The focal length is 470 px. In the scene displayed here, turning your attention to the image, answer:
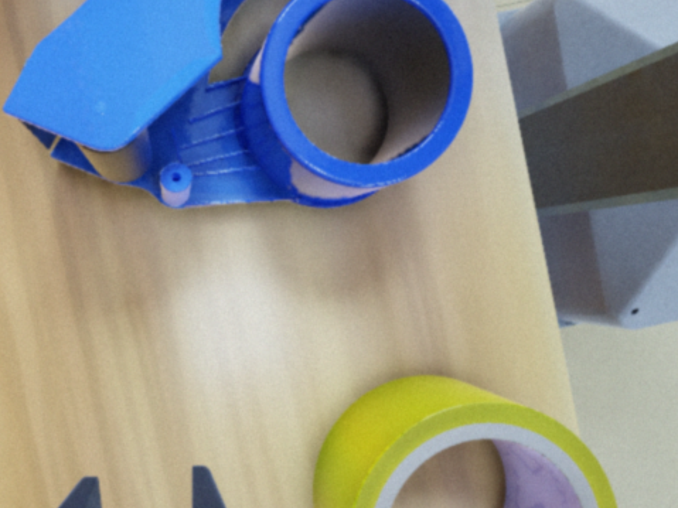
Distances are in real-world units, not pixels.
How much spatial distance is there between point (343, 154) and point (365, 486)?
5.26 inches

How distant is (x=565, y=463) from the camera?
202mm

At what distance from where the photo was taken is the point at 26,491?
0.541 feet

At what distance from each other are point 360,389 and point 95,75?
0.17 meters

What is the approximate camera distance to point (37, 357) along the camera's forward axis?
6.63 inches

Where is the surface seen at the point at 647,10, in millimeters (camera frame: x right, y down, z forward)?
(334, -288, 735)

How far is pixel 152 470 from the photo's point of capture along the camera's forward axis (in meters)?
0.18

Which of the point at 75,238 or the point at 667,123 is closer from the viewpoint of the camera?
the point at 75,238

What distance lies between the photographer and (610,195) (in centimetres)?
54.6

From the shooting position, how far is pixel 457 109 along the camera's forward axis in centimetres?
18.3

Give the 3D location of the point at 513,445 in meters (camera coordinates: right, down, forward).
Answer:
(0.062, 0.080, 0.222)

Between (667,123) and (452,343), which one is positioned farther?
(667,123)

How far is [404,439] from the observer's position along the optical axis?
0.592 ft

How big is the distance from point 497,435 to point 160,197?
0.15 metres

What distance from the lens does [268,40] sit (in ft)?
0.52

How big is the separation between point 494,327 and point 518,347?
14 millimetres

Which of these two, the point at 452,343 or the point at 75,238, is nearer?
the point at 75,238

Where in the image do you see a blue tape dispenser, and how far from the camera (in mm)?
(193, 152), 189 mm
